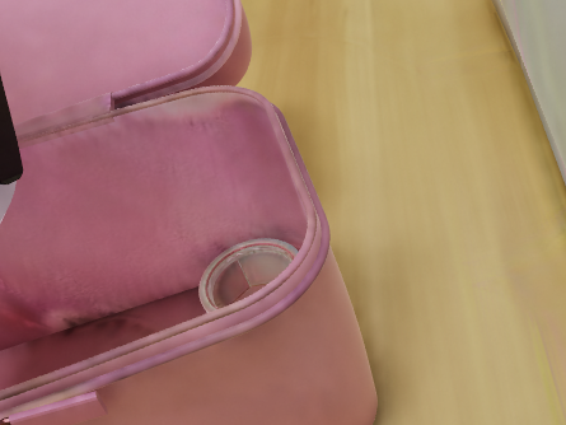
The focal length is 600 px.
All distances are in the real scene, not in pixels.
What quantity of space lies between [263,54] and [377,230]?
0.707 feet

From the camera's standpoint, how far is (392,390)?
9.35 inches

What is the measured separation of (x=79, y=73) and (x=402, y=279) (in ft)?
0.545

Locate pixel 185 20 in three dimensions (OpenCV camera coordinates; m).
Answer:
(-0.039, -0.081, 0.286)

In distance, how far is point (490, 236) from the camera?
0.283 metres

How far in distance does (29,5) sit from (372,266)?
18.3 centimetres

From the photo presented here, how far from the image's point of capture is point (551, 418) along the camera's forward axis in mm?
208

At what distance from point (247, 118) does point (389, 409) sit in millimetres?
127

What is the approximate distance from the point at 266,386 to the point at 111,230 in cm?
12.7

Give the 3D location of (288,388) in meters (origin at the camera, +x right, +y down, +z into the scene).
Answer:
(0.002, 0.054, 0.181)

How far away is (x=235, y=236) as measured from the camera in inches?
11.43

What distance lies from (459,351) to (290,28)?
0.327m

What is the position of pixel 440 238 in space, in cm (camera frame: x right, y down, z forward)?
(7.9, 1.3, 29.1)

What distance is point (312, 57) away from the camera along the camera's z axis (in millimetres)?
452

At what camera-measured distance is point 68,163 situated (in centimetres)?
25.6

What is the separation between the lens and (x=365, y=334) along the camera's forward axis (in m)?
0.262

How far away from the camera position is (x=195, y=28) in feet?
0.935

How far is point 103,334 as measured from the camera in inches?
11.79
